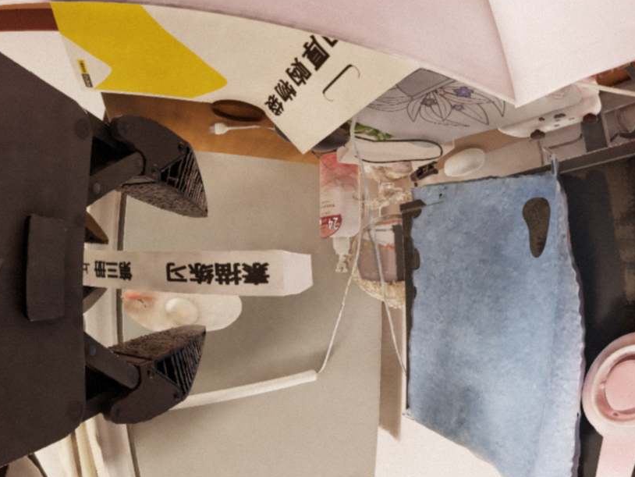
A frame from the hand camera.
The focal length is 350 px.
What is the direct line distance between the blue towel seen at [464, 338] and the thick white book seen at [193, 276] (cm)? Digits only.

33.7

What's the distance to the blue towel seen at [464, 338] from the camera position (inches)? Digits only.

15.2

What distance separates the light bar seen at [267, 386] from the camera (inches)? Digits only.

21.0

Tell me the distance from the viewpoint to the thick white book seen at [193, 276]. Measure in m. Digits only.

0.174

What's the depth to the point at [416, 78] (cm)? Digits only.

25.8

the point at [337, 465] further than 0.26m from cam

yes

